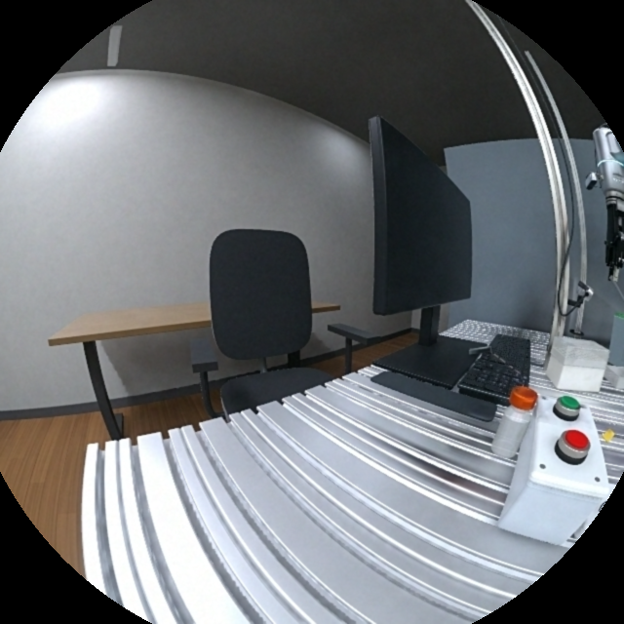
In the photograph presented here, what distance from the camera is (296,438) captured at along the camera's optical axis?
0.236 meters

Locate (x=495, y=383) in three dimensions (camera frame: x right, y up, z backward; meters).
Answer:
(0.280, -0.109, -0.283)

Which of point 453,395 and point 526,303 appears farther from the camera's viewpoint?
point 526,303

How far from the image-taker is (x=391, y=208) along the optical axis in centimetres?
32.0

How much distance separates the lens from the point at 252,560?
94mm

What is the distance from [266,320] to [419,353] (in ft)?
2.260

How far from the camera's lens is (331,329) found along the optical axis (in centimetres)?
103.7

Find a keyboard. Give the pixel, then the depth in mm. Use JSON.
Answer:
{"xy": [496, 363], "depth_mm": 368}

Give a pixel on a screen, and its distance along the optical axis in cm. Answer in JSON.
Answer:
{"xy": [428, 239], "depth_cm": 41.0}

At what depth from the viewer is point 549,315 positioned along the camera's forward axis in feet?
2.040

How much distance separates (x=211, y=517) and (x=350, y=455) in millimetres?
141

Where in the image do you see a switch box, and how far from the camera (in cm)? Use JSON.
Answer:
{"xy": [549, 442], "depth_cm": 9.7}

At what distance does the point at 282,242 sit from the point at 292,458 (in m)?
0.974

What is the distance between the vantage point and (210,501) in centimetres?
13.9

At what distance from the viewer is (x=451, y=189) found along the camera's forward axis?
49.5 cm

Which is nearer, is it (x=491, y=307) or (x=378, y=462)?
(x=378, y=462)

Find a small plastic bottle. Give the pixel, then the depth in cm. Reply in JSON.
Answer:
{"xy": [518, 415], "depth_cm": 15.6}

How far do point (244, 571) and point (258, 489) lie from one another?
0.079 meters

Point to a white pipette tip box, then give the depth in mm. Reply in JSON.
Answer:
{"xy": [565, 358], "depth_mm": 243}

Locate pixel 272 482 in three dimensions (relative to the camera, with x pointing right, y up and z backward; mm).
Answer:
(-34, -147, -171)

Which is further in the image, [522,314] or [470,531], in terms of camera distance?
[522,314]

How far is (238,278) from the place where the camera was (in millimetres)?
959
